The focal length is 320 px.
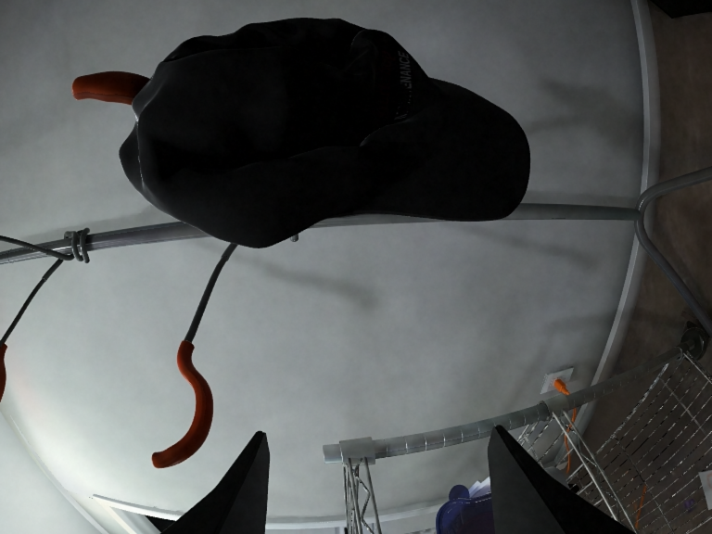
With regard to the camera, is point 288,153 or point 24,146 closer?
point 288,153

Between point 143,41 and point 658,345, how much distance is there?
1548 mm

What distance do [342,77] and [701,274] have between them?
40.74 inches

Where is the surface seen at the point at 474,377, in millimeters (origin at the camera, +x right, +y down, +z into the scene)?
(313, 294, 780)

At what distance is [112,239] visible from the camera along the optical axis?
405 mm

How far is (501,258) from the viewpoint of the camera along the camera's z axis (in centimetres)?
67.1

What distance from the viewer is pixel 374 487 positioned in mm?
898

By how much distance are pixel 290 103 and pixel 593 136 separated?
814 millimetres

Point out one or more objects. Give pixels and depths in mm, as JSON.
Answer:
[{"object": "gray rod", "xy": [132, 236], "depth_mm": 409}, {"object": "dark cap", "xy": [260, 149], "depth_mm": 140}]

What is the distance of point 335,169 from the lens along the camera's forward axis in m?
0.137

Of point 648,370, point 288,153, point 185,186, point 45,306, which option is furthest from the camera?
point 45,306

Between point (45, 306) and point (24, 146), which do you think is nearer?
point (24, 146)

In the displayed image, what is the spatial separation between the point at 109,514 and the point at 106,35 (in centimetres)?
180.1

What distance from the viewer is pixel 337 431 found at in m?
0.780

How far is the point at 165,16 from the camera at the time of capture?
413mm

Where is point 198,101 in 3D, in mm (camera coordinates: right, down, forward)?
(-68, -71, 115)

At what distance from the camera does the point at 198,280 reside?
0.600m

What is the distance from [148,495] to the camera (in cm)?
82.7
